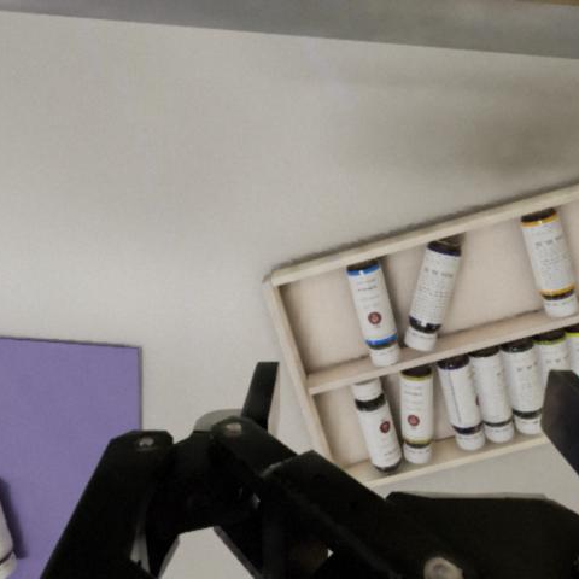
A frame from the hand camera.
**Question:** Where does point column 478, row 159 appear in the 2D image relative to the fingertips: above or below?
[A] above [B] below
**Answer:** [A] above

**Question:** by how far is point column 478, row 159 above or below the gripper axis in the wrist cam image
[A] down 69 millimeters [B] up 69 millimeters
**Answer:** [B] up 69 millimeters

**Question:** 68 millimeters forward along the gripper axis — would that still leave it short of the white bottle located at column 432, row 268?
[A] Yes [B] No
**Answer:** [A] Yes

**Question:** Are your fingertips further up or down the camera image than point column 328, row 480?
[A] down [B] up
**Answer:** [B] up

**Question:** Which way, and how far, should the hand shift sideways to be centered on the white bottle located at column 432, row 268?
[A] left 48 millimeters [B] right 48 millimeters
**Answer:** [B] right 48 millimeters

